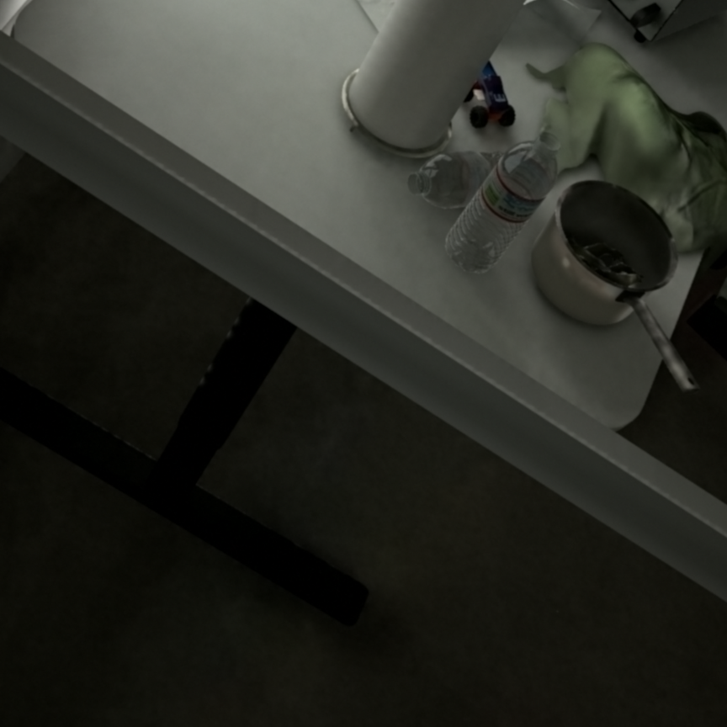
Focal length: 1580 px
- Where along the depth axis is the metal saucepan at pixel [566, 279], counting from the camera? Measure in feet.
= 5.7
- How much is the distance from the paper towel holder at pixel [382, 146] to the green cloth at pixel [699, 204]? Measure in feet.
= 1.4
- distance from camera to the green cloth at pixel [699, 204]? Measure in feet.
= 6.3
